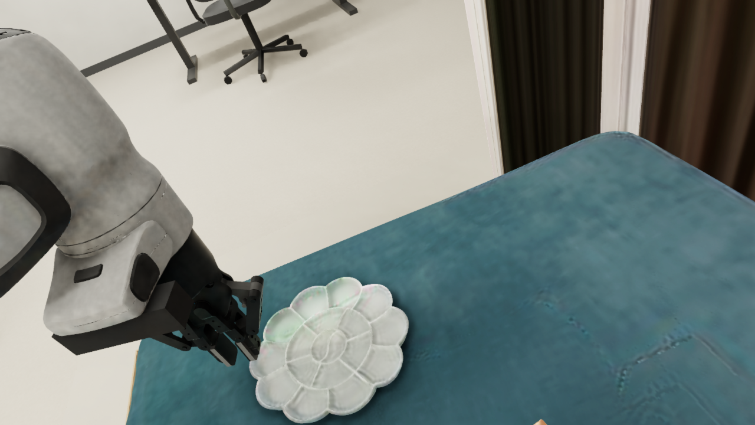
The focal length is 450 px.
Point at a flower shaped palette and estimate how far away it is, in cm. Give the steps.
Pixel: (336, 323)
Edges: (263, 407), (392, 298)
Span in the image = √((392 − 263)² + (407 − 298)²) = 169 px
Real span ≈ 17.3 cm
Distance from the camera = focal length × real span / span in the image = 450 × 17.3 / 169 = 46.1 cm
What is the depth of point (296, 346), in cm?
49.7
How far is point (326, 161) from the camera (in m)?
2.078
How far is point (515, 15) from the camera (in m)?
0.957
